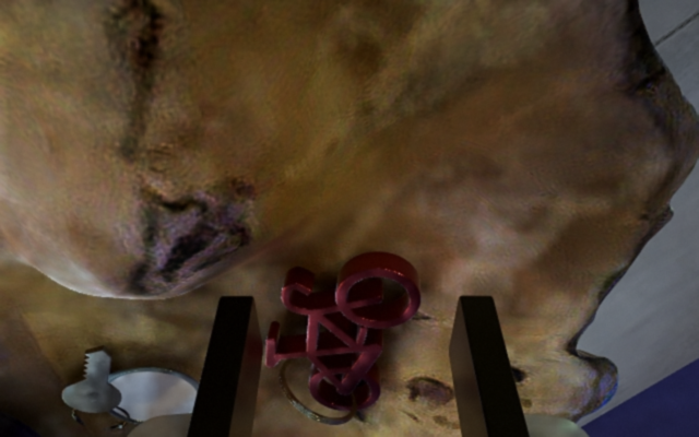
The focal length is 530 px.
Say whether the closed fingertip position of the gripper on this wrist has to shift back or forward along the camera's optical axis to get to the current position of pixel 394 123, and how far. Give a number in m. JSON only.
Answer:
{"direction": "back", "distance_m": 0.021}

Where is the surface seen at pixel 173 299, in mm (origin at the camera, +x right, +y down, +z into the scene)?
(-43, 20, 128)

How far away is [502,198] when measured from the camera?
0.118m

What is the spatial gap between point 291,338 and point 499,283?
0.058m

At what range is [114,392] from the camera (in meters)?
0.151

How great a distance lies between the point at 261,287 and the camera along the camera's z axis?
13.5 centimetres

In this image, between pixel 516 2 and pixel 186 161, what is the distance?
0.053 meters

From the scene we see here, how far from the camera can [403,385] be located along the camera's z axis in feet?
0.507

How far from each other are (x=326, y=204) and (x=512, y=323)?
0.187 feet

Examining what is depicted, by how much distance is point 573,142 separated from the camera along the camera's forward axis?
10.1 centimetres

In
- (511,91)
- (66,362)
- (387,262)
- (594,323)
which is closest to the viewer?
(511,91)

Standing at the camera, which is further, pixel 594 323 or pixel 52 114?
pixel 594 323

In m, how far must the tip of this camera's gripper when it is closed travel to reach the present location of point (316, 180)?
0.039

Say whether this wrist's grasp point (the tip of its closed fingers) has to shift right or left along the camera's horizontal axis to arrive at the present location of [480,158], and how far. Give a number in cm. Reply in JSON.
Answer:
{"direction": "right", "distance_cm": 2.6}

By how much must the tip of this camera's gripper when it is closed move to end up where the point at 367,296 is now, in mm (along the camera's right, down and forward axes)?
(3, -3, 4)

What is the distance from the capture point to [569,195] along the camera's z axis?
0.361 feet

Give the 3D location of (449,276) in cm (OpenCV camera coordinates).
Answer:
(2.5, 1.4, 13.1)

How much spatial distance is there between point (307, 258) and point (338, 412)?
2.73 inches

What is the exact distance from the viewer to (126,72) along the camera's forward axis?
64 millimetres

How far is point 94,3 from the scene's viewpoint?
0.192 feet

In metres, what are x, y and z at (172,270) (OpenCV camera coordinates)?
(-0.030, 0.009, 0.089)

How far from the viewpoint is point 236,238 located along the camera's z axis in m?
0.088

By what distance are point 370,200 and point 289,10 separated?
56 mm

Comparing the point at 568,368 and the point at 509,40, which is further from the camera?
the point at 568,368

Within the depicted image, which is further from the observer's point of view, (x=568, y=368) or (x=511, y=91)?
(x=568, y=368)

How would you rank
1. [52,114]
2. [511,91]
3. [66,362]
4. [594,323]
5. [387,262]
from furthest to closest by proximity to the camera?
[594,323], [66,362], [387,262], [511,91], [52,114]

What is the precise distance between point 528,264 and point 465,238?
0.015 meters
